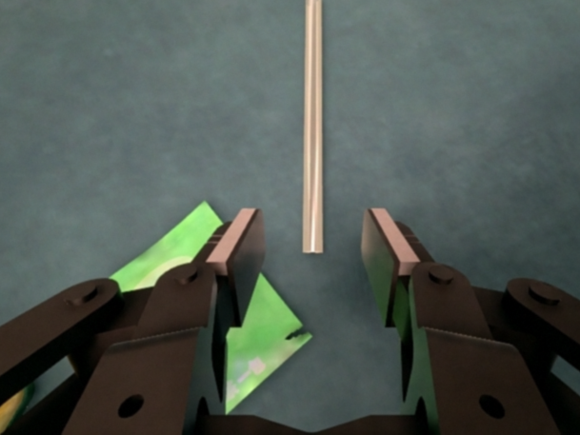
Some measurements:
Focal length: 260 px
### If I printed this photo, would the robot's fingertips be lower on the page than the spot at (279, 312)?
no

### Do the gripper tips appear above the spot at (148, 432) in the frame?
yes

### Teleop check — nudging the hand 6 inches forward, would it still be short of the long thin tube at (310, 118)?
no

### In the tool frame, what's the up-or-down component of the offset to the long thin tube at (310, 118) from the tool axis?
1.4 inches up

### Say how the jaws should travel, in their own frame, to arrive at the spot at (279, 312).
0.7 inches to the left; 2.4 inches down; 0.9 inches forward

